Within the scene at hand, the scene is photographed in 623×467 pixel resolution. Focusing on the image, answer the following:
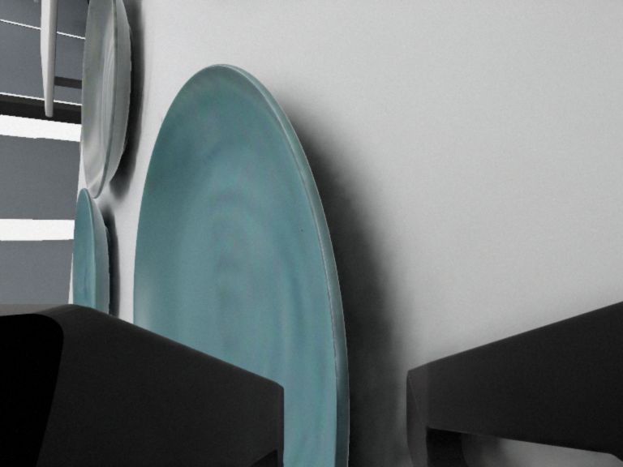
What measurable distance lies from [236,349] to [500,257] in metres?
0.113

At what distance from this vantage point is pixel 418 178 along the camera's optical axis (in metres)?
0.094

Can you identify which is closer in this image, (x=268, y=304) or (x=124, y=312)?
(x=268, y=304)

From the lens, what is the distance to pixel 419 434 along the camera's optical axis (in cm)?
7.6

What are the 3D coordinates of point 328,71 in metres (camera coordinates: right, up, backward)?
(0.005, 0.045, -0.121)

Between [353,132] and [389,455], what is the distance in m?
0.078

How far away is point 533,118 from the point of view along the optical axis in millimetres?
73

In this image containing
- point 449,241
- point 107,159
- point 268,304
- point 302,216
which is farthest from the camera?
point 107,159

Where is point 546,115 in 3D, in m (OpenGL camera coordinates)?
(0.038, 0.019, -0.071)

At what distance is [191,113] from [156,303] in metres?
0.106

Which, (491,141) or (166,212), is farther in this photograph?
(166,212)

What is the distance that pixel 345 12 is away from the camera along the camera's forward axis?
115 millimetres

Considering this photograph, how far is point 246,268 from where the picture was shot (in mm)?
155

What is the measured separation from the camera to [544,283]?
71mm

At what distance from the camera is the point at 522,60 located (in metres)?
0.074

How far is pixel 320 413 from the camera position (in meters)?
0.113

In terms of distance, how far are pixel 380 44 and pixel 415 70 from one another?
15 millimetres
